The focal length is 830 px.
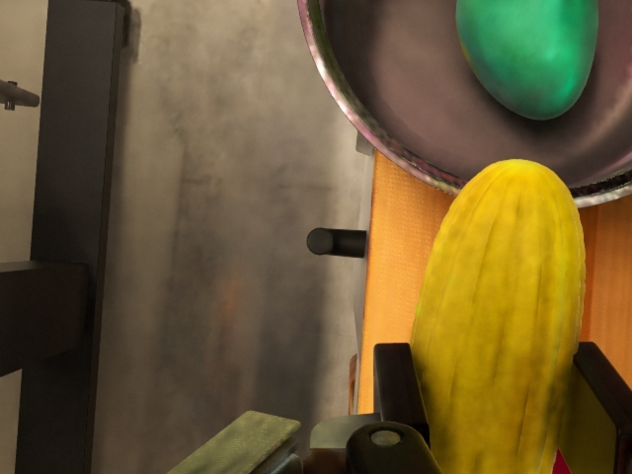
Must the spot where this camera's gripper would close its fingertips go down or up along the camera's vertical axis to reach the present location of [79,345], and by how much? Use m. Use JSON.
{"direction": "down", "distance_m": 0.075}

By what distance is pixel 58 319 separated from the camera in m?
0.752

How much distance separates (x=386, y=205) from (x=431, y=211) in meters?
0.015

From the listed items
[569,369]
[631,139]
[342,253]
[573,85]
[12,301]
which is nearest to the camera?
[569,369]

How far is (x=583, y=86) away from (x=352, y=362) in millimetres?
391

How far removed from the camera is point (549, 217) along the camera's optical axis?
0.466ft

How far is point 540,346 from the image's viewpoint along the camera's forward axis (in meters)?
0.146

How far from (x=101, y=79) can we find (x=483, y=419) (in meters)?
0.744

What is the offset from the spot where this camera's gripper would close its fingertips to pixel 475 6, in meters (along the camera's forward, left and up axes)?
(0.070, -0.012, 0.097)

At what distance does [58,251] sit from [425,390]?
72.7 cm

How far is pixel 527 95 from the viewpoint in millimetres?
243

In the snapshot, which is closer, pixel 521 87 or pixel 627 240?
pixel 521 87

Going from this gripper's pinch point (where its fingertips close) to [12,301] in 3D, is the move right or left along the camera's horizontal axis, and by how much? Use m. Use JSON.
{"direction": "left", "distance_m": 0.266}

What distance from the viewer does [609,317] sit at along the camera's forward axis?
280mm

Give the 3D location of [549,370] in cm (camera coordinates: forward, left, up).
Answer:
(14.9, -4.2, -2.4)

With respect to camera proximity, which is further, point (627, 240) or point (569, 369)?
point (627, 240)

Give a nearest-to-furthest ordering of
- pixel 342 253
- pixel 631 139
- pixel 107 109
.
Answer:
pixel 631 139, pixel 342 253, pixel 107 109

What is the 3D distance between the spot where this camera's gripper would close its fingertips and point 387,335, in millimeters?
115

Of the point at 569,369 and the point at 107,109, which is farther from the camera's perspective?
the point at 107,109

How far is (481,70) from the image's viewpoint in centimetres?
25.3

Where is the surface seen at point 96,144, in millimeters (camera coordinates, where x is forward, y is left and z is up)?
(829, 217, 91)

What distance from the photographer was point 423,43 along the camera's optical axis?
280 millimetres

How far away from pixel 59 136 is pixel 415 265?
62.8cm

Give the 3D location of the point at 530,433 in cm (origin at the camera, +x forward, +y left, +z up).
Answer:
(15.3, -4.0, -3.6)

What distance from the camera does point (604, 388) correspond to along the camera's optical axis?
0.465ft

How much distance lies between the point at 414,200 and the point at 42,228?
2.054ft

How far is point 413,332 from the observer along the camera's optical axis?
16.4cm
